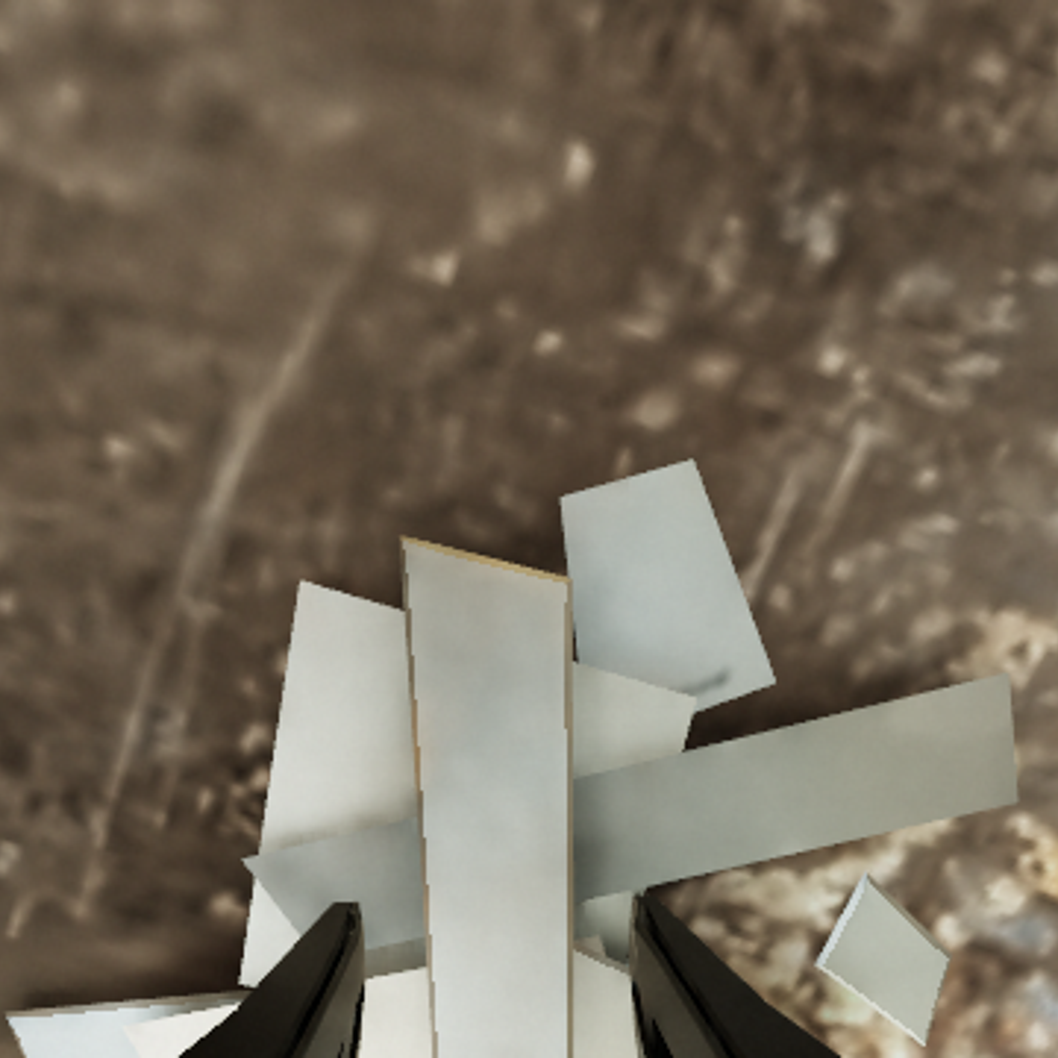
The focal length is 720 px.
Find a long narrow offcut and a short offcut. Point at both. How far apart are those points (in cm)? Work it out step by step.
Long narrow offcut: pixel (706, 800), depth ≈ 12.9 cm
Short offcut: pixel (886, 941), depth ≈ 14.3 cm
Offset in the image plane ≈ 5.3 cm
Depth offset = 14.3 - 12.9 = 1.4 cm
Straight-line distance = √(offset in the image plane² + depth offset²) = √(5.3² + 1.4²) = 5.5 cm
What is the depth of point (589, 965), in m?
0.129
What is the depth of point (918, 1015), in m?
0.148
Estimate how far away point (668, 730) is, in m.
0.129
